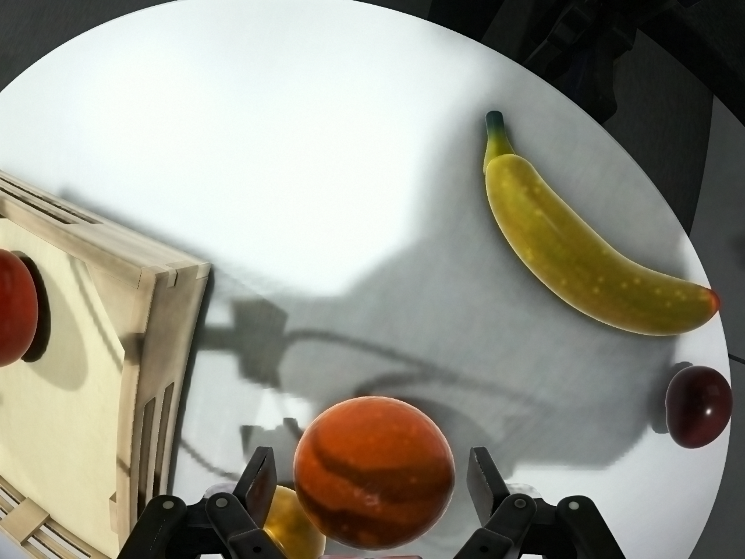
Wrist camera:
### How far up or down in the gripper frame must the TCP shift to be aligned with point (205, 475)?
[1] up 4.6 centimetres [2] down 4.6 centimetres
2

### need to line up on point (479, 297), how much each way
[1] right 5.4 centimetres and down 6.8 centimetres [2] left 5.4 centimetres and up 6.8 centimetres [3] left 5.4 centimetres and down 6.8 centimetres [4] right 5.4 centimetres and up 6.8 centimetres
4

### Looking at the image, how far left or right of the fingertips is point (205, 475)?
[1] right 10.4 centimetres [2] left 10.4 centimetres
2

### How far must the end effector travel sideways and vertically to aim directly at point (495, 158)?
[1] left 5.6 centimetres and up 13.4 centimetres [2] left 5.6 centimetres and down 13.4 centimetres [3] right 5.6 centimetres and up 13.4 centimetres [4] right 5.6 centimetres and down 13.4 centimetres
3

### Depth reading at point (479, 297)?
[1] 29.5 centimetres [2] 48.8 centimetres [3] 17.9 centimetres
3

